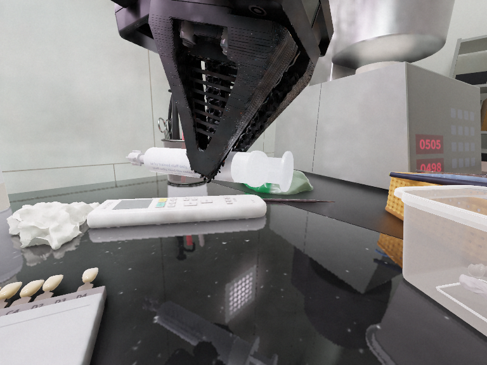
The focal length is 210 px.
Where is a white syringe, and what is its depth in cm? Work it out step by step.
Location: (252, 175)
Edge pixels: (224, 161), (292, 172)
Apparent span = sqrt((292 - 224)^2 + (172 - 161)^2) = 69 px
Actual span ≈ 3.8 cm
Distance from the camera = focal length * actual span / apparent span = 210 * 3.8 / 69 = 11.6 cm
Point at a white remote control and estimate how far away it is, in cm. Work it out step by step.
Location: (158, 211)
Edge pixels: (88, 214), (265, 203)
Apparent span = sqrt((265 - 88)^2 + (214 - 203)^2) = 177 px
Actual span ≈ 17.0 cm
Distance from the camera = focal length * actual span / apparent span = 210 * 17.0 / 177 = 20.2 cm
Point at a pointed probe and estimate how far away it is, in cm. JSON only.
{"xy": [268, 199], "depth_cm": 27.9}
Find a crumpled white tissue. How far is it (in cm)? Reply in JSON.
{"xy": [56, 227], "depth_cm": 16.3}
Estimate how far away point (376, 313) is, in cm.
10.6
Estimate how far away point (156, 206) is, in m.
0.206
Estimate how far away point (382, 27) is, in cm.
37.7
